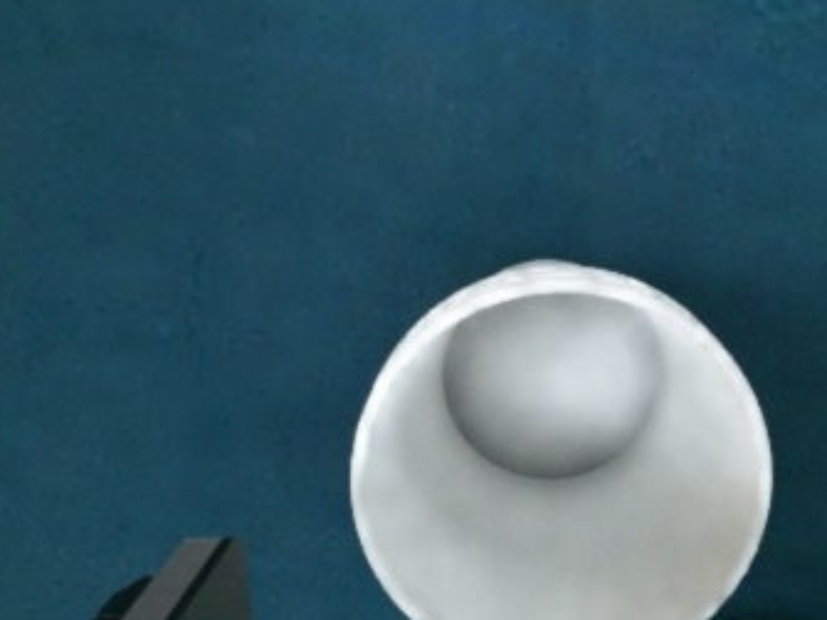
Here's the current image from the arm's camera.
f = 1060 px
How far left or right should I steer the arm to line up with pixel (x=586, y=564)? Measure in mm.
Right: 8 millimeters
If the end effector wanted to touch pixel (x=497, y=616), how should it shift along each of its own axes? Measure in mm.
Left: 11 millimeters, down: 30 millimeters, forward: 45 millimeters
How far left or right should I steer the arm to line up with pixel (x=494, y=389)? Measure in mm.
Left: 13 millimeters
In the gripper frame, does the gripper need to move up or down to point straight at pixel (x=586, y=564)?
Down
